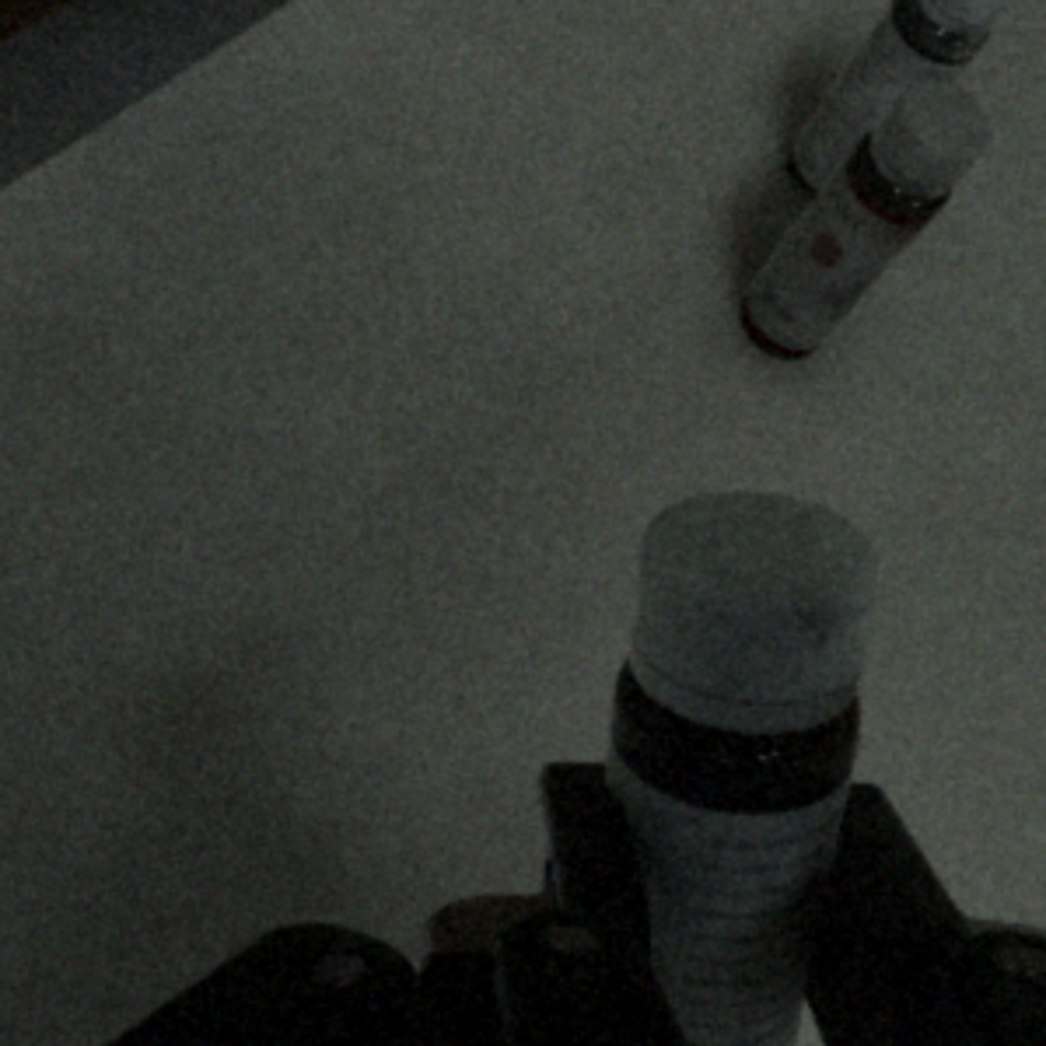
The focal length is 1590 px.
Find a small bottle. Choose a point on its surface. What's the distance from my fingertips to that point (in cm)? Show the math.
Where the fingertips would meet: pixel (702, 853), depth ≈ 17.1 cm
Small bottle: pixel (862, 253), depth ≈ 36.4 cm
Forward = object depth - fingertip depth = 36.4 - 17.1 = 19.3 cm
Right of the fingertips ≈ 7.0 cm
Down from the fingertips ≈ -11.0 cm
Total distance = sqrt(forward^2 + right^2 + down^2) = sqrt(19.3^2 + 7.0^2 + (-11.0)^2) = 23.3 cm
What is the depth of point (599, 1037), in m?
0.111
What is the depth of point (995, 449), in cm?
41.3
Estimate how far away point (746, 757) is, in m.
0.145
